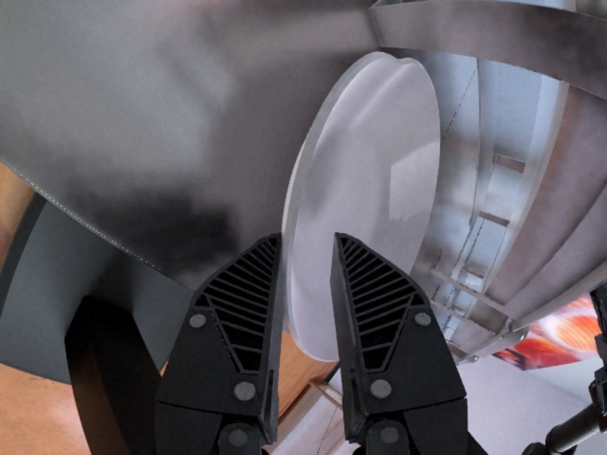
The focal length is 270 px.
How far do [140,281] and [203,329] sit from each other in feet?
2.094

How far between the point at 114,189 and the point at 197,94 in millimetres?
40

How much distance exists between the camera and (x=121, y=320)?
0.500 meters

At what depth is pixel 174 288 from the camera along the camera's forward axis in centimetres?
64.8

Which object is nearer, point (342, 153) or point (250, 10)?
point (250, 10)

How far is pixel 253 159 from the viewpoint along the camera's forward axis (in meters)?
0.103

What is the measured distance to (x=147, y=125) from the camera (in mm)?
69

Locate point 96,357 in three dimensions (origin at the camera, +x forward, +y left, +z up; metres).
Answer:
(0.338, 0.367, -0.231)

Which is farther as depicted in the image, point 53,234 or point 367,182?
point 53,234

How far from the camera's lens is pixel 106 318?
455 mm

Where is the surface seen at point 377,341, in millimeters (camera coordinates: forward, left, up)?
(63, -19, -29)

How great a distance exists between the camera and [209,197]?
0.311 ft

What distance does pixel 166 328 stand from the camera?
2.188 feet

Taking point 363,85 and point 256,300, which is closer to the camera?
point 256,300

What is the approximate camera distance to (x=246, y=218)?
0.111m

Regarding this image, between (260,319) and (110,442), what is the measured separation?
0.440 m

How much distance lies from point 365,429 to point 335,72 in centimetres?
13.8

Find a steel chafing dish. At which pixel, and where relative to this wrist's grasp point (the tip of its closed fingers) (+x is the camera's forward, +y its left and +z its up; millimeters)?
(483,319), offset (381, -405, -196)
